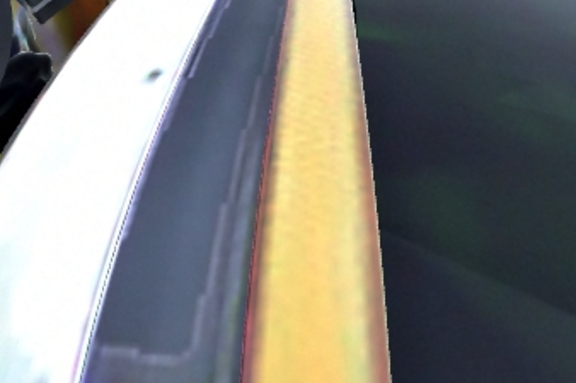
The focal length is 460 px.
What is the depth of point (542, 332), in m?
0.151
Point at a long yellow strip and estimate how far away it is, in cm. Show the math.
Pixel: (336, 360)
Endpoints: (245, 313), (385, 313)
Size in the image = 385 - 245 = 140 px
Real size: about 3.2 cm
Distance from the camera = focal length * real size / size in the image = 460 * 3.2 / 140 = 10.5 cm
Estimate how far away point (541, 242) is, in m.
0.173
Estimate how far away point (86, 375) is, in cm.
14.9
